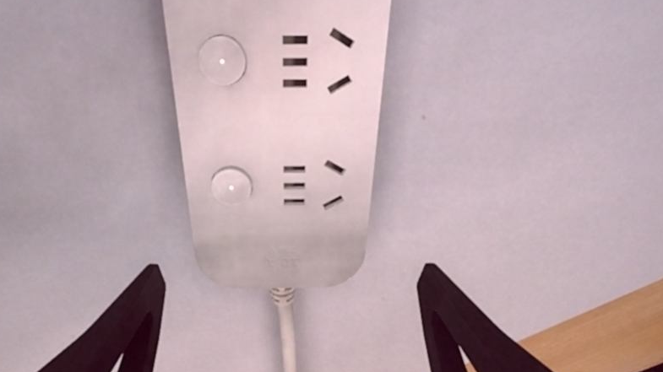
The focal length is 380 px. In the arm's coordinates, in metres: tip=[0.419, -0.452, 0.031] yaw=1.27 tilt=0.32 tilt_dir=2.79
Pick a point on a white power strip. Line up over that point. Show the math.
White power strip: pixel (278, 181)
Spot straight below the gripper: (290, 245)
Gap right in the picture: about -0.004 m
Gap up in the picture: about 0.027 m
Picture right, in the arm's axes = (cos(yaw), sin(yaw)) = (cos(1.27), sin(1.27)) = (0.296, 0.955)
Picture up, in the arm's axes = (-sin(yaw), cos(yaw)) = (-0.955, 0.296)
Move = gap right * picture right + gap up * picture up = -0.004 * (0.296, 0.955) + 0.027 * (-0.955, 0.296) = (-0.027, 0.004) m
Target = tip + move = (0.419, -0.452) + (-0.027, 0.004) = (0.392, -0.448) m
Length of the move = sqrt((-0.027)^2 + 0.004^2) = 0.027 m
Lined up before the move (within 0.02 m)? 0.027 >= 0.02, so no
